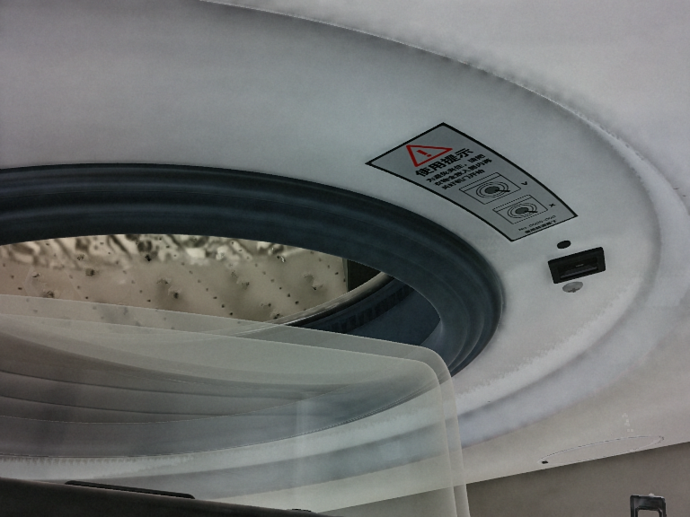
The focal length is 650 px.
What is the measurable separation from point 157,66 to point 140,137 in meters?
0.027

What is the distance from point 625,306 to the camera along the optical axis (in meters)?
0.318

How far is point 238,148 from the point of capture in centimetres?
17.8

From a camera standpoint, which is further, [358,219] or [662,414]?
[662,414]

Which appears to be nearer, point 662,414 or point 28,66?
point 28,66

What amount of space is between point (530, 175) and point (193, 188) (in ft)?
0.337

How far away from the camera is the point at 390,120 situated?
17.4cm

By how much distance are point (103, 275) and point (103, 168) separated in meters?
0.459

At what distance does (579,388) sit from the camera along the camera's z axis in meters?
0.390

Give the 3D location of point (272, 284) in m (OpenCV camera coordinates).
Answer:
(-0.069, 0.025, 0.627)

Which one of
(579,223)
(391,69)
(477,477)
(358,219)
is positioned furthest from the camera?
(477,477)

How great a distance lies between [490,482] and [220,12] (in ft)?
2.158

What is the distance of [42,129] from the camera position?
16.1cm

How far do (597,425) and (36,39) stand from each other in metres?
0.449

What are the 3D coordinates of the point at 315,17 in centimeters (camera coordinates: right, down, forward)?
(-0.5, -4.5, 12.1)

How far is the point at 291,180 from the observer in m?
0.196

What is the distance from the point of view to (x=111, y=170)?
180mm

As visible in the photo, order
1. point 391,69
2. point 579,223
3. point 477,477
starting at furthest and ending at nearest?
1. point 477,477
2. point 579,223
3. point 391,69

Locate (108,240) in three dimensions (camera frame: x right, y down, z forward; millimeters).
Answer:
(-227, -17, 626)

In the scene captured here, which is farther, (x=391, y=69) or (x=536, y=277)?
(x=536, y=277)

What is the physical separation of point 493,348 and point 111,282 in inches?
15.39

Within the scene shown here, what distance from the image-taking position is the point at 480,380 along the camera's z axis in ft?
1.320

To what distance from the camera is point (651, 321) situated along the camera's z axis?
31.1cm
